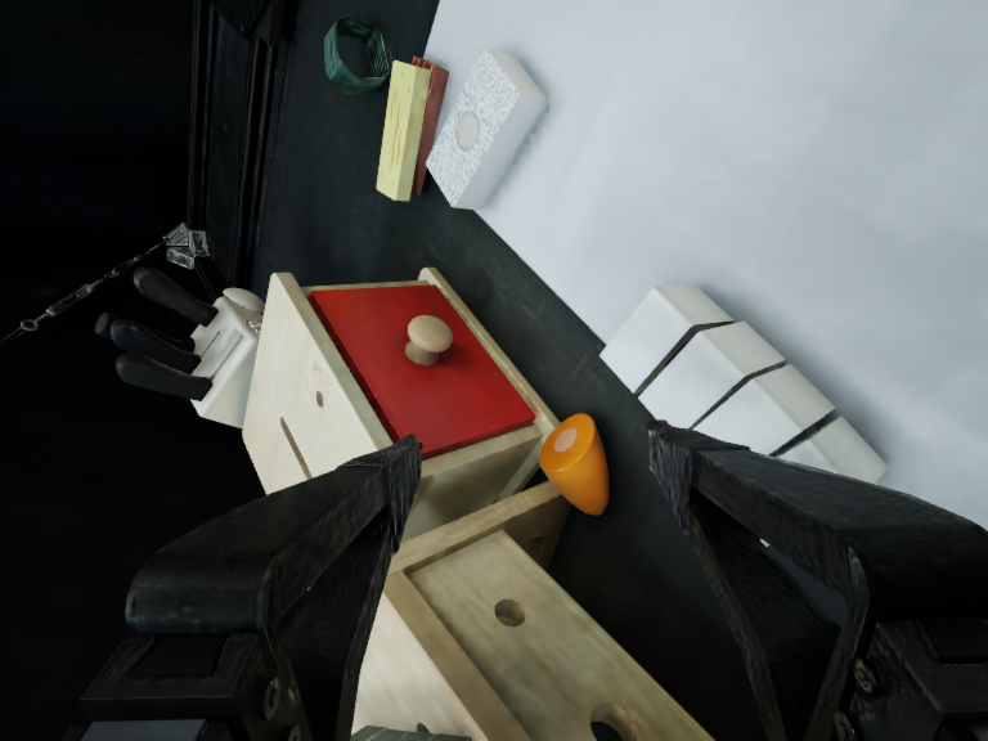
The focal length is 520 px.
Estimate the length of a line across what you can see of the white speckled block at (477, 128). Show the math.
True size ≈ 4.4 cm
Edges: (449, 114), (519, 150)
Size in pixels = sqrt((519 - 449)^2 + (150 - 114)^2) = 79 px
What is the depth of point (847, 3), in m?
0.16
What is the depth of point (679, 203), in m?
0.21
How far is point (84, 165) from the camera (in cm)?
61.3
